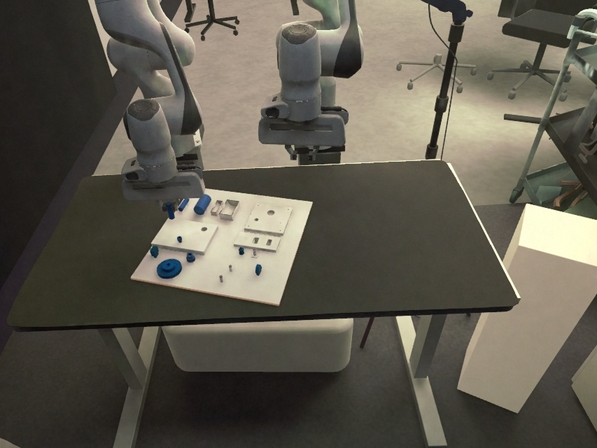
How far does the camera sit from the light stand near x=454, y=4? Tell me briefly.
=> Roughly 116 centimetres from the viewpoint.
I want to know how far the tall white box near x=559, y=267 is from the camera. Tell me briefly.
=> Approximately 121 centimetres.
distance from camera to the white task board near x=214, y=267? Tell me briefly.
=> Estimated at 111 centimetres.
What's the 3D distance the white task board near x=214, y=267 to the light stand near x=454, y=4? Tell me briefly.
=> 92 centimetres
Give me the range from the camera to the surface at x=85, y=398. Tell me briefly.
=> Its depth is about 175 centimetres.
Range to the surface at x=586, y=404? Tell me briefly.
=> Roughly 163 centimetres.
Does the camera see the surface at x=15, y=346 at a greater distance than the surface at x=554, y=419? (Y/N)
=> Y
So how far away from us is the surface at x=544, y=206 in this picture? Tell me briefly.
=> 238 centimetres from the camera.
